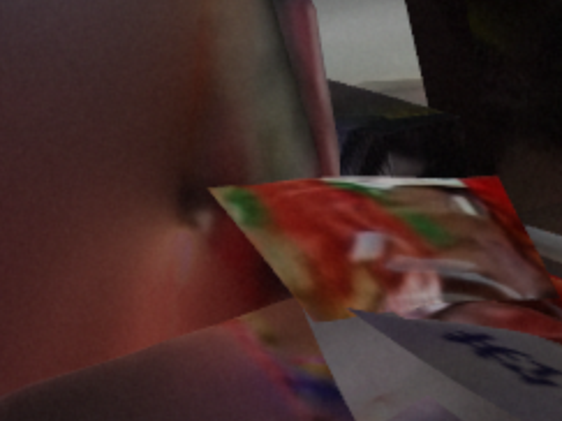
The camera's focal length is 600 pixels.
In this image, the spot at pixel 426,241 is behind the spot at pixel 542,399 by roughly 0.121 meters.
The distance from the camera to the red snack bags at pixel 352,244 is 0.287 meters.
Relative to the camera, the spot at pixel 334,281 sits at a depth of 0.276 meters.
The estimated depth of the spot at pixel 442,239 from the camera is 0.286 meters.
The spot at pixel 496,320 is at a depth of 0.231 meters.
